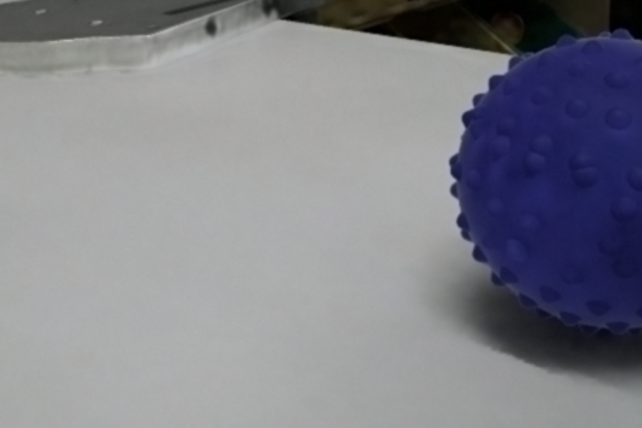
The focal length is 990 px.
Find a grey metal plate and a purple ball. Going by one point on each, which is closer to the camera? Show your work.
Grey metal plate: pixel (172, 10), depth ≈ 67.3 cm
Purple ball: pixel (566, 218), depth ≈ 24.8 cm
Depths: 24.8 < 67.3
Closer to the camera: purple ball
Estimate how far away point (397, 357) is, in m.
0.280
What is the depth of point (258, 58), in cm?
61.6
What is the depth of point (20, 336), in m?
0.307
